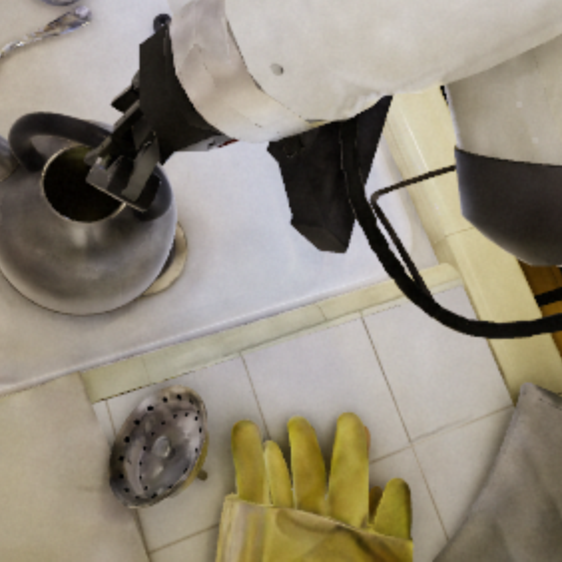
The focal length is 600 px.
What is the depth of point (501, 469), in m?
0.48
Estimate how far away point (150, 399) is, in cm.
43.9
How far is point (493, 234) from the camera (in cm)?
25.9
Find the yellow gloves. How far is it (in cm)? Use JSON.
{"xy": [289, 517], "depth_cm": 40.1}
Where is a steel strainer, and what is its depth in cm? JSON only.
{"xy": [160, 453], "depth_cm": 40.5}
